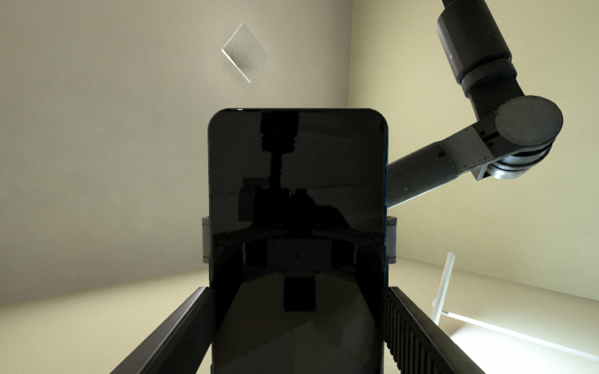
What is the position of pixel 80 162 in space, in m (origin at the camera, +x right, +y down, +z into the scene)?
(-0.902, -0.101, 1.242)

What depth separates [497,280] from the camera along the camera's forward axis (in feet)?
5.499

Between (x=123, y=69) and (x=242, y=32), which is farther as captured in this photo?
(x=242, y=32)

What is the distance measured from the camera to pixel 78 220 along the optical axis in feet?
4.086

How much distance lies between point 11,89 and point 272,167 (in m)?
1.449

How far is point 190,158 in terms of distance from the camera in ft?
5.157

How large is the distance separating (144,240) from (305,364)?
4.938ft

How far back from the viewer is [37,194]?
1.150m

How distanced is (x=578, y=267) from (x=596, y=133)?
2.171 feet

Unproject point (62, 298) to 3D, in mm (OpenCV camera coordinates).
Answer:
(-932, 436, 1183)

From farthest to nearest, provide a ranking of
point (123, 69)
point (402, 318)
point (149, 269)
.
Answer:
point (149, 269), point (123, 69), point (402, 318)

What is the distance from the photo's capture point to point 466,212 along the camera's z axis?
6.078ft

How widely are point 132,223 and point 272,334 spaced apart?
1475 mm

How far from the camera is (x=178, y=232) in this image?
154.4 cm

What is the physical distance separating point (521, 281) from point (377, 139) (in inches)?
79.06

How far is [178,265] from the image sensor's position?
1552mm

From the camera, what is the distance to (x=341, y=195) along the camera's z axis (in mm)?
127

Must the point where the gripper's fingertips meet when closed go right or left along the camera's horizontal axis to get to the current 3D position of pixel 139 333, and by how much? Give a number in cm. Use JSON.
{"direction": "left", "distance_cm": 50.2}

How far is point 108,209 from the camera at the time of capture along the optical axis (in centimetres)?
131.9

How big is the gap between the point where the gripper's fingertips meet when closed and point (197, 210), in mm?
1570

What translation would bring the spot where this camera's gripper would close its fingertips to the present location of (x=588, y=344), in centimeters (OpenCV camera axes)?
(96.9, 47.6, 86.8)

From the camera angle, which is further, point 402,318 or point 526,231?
point 526,231

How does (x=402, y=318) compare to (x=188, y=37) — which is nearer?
(x=402, y=318)

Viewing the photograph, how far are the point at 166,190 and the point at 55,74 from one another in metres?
0.628

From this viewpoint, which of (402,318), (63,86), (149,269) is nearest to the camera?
(402,318)

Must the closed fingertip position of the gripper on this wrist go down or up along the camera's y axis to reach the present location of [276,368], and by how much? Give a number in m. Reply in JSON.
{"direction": "down", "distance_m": 0.026}

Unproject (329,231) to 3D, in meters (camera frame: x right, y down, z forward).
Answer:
(0.013, 0.019, 0.128)
